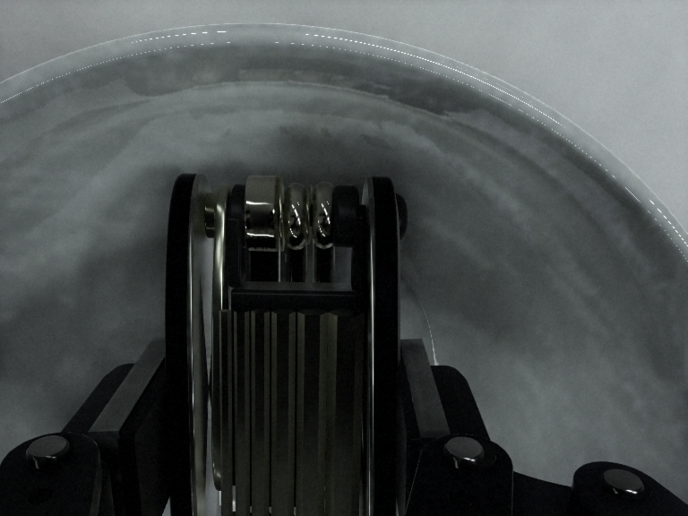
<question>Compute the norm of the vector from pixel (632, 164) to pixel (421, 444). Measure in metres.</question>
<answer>That's roughly 0.107 m.</answer>
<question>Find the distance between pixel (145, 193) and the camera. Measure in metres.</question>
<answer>0.139 m from the camera.</answer>
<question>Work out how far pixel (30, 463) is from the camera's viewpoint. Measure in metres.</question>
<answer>Around 0.083 m.</answer>
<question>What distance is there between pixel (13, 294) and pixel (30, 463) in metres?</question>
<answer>The distance is about 0.060 m.</answer>
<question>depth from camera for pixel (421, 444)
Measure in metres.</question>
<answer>It's about 0.093 m away.</answer>
